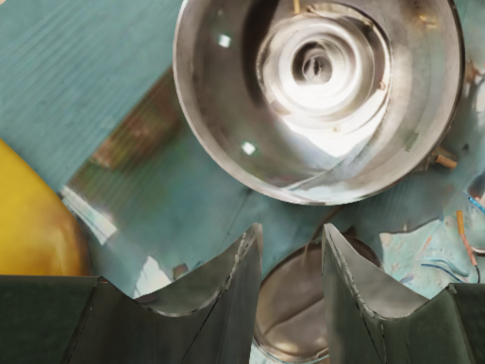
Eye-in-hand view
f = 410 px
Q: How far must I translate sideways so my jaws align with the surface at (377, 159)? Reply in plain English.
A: The TCP must translate sideways to align with the surface at (377, 159), by 4.3 cm to the right.
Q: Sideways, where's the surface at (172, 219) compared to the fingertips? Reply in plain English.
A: Measured left/right from the fingertips, the surface at (172, 219) sits 6.7 cm to the left.
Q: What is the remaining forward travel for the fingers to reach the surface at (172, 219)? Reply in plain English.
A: Projected onto the approach axis, the distance from the fingertips to the surface at (172, 219) comes to 4.5 cm.
